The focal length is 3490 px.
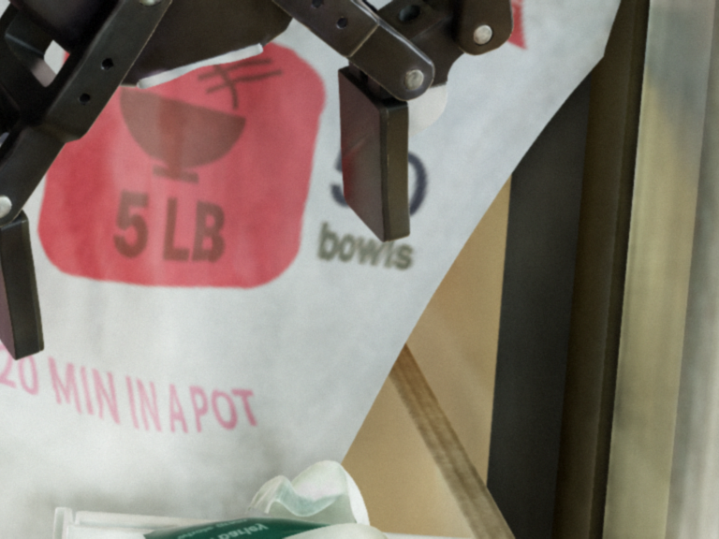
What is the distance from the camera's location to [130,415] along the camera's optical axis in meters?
0.887

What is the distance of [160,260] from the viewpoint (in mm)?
881

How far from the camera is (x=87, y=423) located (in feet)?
2.909

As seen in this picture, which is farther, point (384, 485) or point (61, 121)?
point (384, 485)

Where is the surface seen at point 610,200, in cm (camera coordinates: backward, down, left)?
(-92.8, -1.8, -6.7)

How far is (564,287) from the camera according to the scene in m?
0.958

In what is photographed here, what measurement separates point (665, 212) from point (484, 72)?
63 mm

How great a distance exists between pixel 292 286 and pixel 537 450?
0.108 m

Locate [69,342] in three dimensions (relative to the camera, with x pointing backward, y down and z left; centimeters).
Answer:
(-88.6, 1.9, 7.3)

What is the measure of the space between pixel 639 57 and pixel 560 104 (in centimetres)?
2.4

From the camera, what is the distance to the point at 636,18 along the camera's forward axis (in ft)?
2.971

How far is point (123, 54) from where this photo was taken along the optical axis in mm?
733

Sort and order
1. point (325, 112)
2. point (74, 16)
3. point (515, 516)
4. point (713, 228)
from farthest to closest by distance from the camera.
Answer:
point (515, 516), point (325, 112), point (713, 228), point (74, 16)

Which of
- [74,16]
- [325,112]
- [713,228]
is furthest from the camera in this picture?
[325,112]

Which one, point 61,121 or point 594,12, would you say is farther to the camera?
point 594,12

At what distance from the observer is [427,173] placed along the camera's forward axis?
901mm

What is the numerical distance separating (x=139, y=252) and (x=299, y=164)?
0.156ft

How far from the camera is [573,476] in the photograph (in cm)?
96.4

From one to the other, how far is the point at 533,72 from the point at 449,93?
0.075ft

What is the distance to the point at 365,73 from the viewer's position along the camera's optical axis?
0.791m

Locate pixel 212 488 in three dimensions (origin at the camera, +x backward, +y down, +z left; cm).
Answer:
(-90.2, 5.7, 3.8)

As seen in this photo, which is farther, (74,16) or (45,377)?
(45,377)

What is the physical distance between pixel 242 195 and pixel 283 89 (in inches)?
1.14
